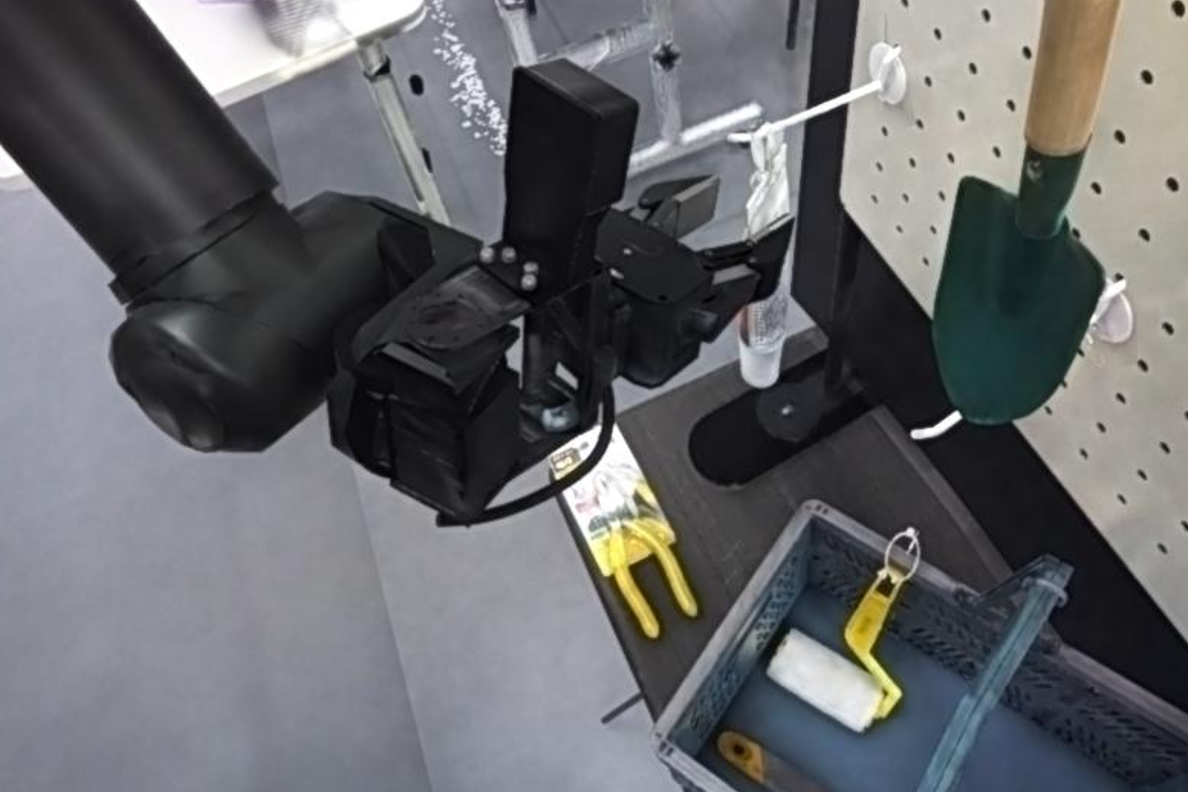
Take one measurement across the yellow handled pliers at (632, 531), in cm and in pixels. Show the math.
Real span ≈ 7.0 cm
Endpoints: (593, 551), (664, 516)
Apparent span = √((664 − 593)² + (551 − 516)²) = 79 px
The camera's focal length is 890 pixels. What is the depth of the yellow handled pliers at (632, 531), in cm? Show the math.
Depth = focal length × real span ÷ apparent span = 890 × 7.0 ÷ 79 = 78.9 cm
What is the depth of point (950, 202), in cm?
48.5
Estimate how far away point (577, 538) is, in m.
0.792
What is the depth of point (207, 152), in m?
0.351
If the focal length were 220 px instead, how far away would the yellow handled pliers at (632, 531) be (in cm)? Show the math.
Depth = focal length × real span ÷ apparent span = 220 × 7.0 ÷ 79 = 19.5 cm
